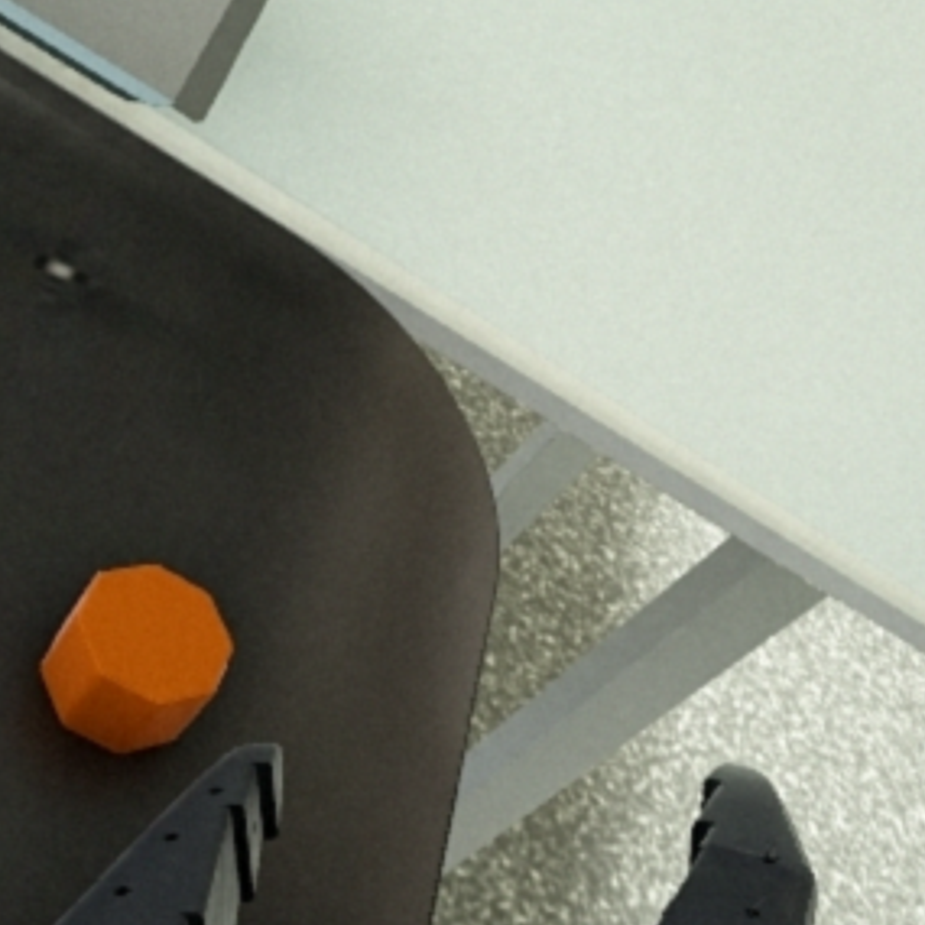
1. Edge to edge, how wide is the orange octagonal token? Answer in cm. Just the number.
2.9
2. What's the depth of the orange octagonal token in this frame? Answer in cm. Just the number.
23.8
